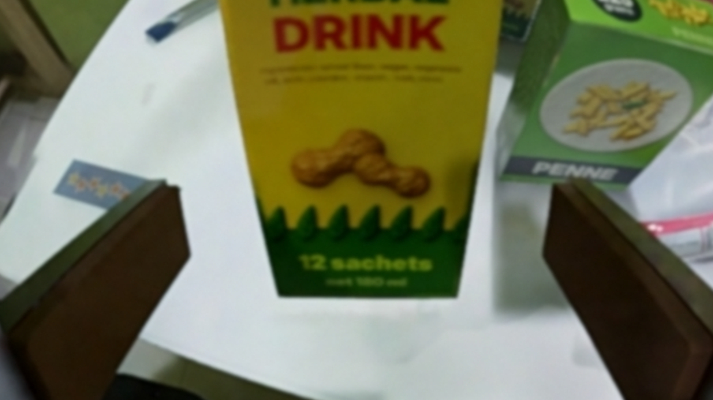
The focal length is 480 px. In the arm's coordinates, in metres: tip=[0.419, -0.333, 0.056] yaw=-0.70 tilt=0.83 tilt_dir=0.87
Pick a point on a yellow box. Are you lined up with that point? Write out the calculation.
Yellow box: at (359, 206)
Where the gripper would land if it went straight down: (370, 285)
Error right in the image ≈ -0.002 m
Error up in the image ≈ 0.012 m
Image right, in the arm's axes = (cos(yaw), sin(yaw)) = (cos(-0.70), sin(-0.70)) = (0.765, -0.644)
Image up, in the arm's axes = (-sin(yaw), cos(yaw)) = (0.644, 0.765)
Move = error right · image right + error up · image up = -0.002 · (0.765, -0.644) + 0.012 · (0.644, 0.765) = (0.006, 0.010) m
Goal = tip + move = (0.419, -0.333) + (0.006, 0.010) = (0.425, -0.323) m
Distance to move = √(0.006² + 0.010²) = 0.012 m
Lined up (within 0.02 m)? 0.012 < 0.02, so yes
